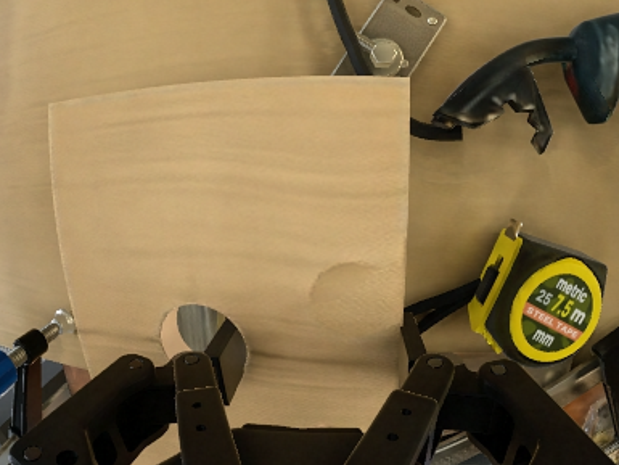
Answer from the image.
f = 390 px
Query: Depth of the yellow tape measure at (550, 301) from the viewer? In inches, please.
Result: Around 6.2 inches.
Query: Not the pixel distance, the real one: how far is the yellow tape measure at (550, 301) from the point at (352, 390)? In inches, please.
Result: Close to 4.0 inches.
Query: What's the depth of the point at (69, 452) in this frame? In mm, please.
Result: About 70 millimeters.
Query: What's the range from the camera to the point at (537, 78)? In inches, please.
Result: Roughly 6.9 inches.
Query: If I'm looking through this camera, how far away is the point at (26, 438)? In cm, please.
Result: 7.0 centimeters from the camera.
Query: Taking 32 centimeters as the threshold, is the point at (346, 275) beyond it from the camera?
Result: no
